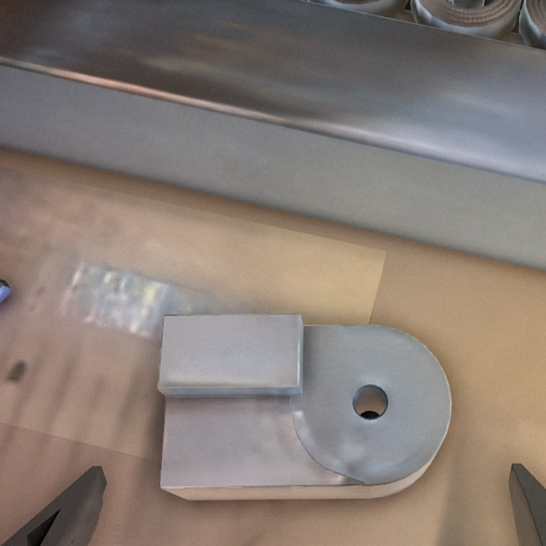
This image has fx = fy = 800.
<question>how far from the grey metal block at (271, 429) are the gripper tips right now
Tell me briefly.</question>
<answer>approx 0.9 cm</answer>
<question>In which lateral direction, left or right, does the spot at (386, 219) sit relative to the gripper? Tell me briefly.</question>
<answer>Right, I think.</answer>
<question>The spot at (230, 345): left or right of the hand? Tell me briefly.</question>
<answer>My answer: left.</answer>
